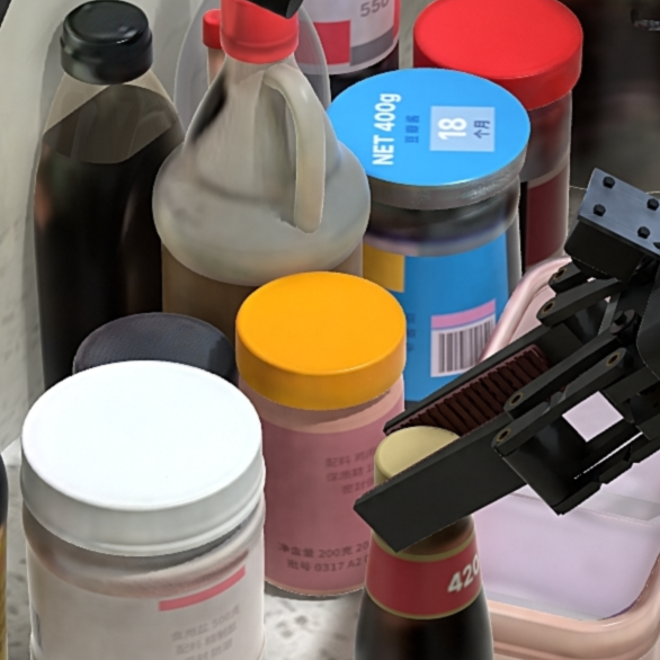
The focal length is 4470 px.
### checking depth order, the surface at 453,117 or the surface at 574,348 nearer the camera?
The surface at 574,348

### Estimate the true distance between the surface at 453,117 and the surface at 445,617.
Roughly 0.36 m

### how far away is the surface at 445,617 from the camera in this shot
Roughly 1.53 m

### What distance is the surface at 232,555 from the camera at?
Roughly 1.68 m

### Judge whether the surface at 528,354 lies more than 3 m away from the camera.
No

